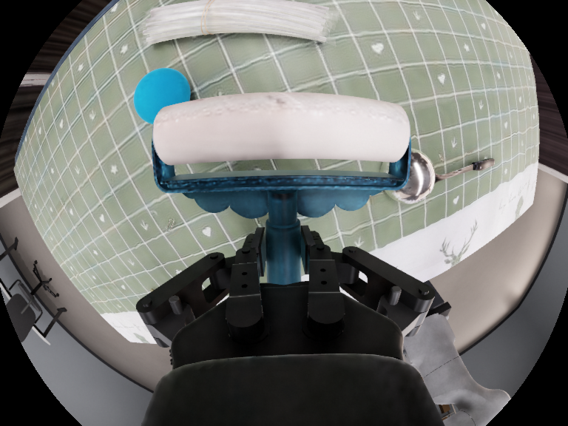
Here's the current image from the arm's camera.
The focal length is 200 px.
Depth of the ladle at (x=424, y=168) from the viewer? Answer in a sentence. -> Seen from the camera, the ladle at (x=424, y=168) lies at a depth of 7 inches.
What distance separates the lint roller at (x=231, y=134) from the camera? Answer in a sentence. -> Measured from the camera, the lint roller at (x=231, y=134) is 4 inches away.
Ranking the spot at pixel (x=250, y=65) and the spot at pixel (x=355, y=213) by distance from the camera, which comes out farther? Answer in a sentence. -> Looking at the spot at pixel (x=250, y=65) and the spot at pixel (x=355, y=213), the one further back is the spot at pixel (x=355, y=213).
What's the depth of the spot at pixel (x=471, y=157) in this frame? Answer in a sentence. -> In this image, the depth of the spot at pixel (x=471, y=157) is roughly 9 inches.
